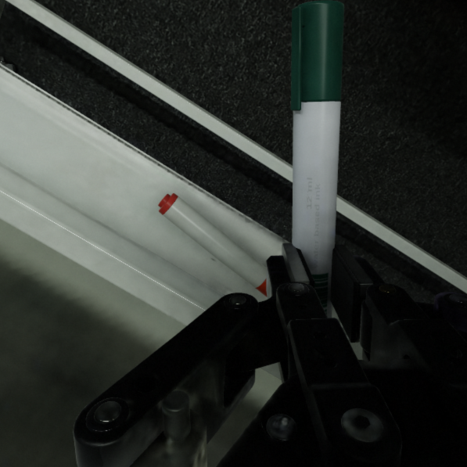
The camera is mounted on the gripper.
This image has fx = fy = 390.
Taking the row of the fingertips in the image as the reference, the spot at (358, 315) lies below it.
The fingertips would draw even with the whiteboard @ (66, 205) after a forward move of 5.3 inches.
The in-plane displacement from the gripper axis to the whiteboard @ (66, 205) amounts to 6.3 inches to the left and 0.5 inches down.
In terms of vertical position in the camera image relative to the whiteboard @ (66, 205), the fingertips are further down.
